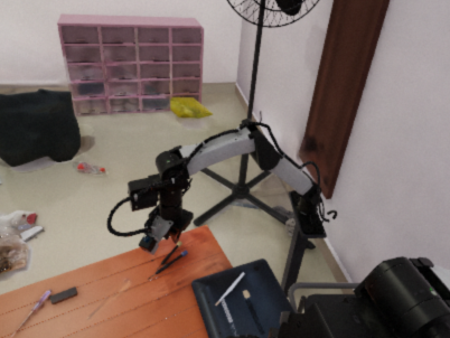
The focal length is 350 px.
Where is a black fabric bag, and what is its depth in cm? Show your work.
Location: (45, 114)
Edges: (26, 92), (33, 160)
Span in the image = √((33 - 26)² + (160 - 92)²) = 68 px
True span ≈ 36.9 cm
Distance = focal length · true span / span in the image = 350 · 36.9 / 68 = 189.9 cm
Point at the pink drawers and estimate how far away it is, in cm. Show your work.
Location: (148, 57)
Edges: (64, 64), (202, 64)
Span in the image = 202 - 64 = 138 px
True span ≈ 88.0 cm
Distance = focal length · true span / span in the image = 350 · 88.0 / 138 = 223.2 cm
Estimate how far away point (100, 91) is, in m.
2.363
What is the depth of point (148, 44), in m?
2.305
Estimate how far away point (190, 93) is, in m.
2.596
